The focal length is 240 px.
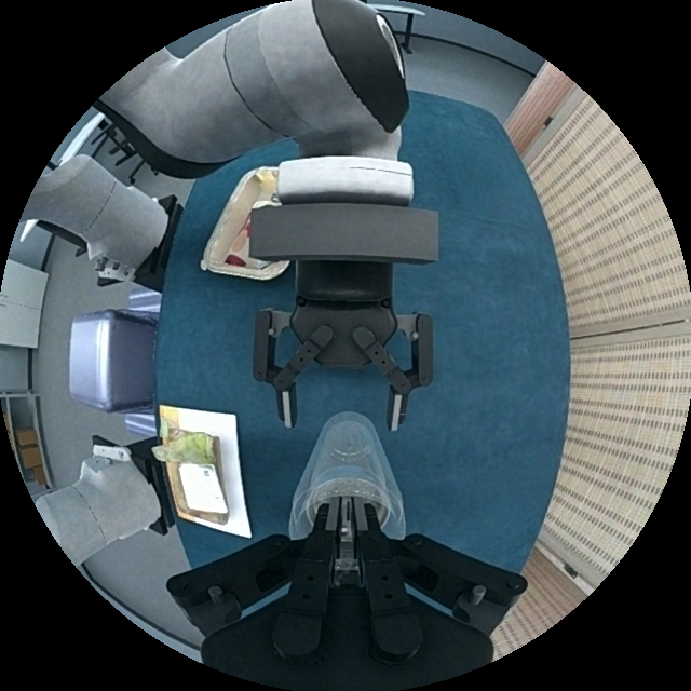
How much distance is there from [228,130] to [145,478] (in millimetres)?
500

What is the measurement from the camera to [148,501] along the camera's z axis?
0.256m

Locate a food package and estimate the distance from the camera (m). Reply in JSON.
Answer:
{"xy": [197, 500], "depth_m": 0.251}

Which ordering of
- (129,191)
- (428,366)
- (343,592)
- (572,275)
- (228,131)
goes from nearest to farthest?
1. (343,592)
2. (228,131)
3. (428,366)
4. (129,191)
5. (572,275)

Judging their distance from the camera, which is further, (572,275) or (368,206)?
(572,275)

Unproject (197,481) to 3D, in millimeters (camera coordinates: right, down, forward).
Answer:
(-207, 189, 254)

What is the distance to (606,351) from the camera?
325mm

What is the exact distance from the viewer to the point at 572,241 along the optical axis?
36.0 centimetres

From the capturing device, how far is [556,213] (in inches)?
14.62

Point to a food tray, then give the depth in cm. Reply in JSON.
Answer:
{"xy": [242, 197], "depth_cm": 29.4}

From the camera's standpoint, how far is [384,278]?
15.5cm

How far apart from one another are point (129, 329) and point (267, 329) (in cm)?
41.8

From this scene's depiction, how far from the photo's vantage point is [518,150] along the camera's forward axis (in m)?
0.404

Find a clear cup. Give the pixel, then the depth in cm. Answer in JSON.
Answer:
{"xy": [356, 442], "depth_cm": 16.5}

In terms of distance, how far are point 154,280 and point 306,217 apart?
0.486 meters

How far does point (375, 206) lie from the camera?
97 millimetres

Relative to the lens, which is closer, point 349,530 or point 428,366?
point 349,530

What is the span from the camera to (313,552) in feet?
0.237

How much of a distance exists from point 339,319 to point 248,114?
0.483 ft

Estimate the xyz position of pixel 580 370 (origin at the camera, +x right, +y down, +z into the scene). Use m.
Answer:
(0.594, 0.064, 0.400)
